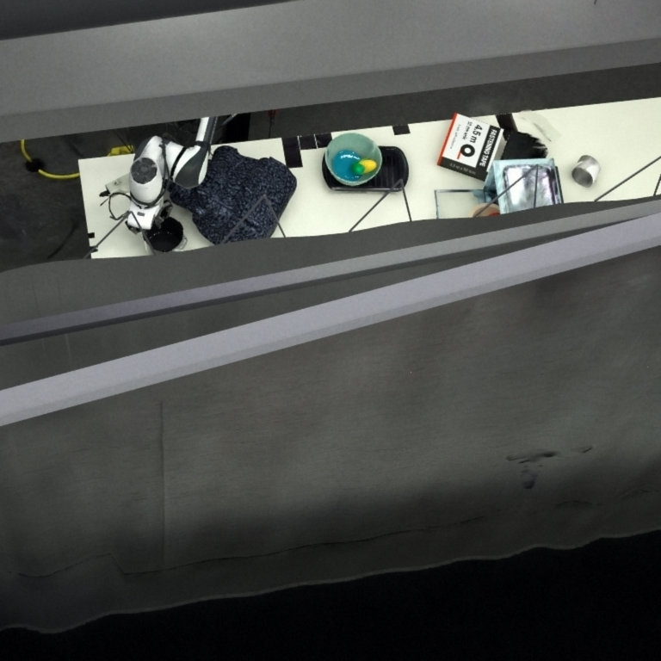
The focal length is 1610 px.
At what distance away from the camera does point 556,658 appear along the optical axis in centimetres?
502.0

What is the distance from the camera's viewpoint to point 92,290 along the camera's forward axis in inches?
111.51

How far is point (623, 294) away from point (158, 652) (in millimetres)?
2221

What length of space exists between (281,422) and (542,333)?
0.630 metres

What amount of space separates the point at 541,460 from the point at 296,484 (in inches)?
26.83

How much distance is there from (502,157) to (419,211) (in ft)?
0.976

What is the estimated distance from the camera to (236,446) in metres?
3.729

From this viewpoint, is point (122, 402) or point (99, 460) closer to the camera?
point (122, 402)

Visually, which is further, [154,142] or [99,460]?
[154,142]

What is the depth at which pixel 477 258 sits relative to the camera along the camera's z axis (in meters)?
2.988

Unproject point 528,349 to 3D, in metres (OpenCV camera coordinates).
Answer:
(0.430, 0.042, 3.481)

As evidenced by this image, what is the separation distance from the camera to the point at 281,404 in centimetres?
350.9

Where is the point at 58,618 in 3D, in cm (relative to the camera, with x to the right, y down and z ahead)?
(-80.5, 85.3, 476.4)

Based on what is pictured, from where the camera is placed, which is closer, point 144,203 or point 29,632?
point 144,203

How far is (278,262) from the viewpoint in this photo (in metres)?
2.862

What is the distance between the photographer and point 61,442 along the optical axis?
11.461 feet

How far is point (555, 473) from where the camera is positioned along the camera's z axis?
14.360ft
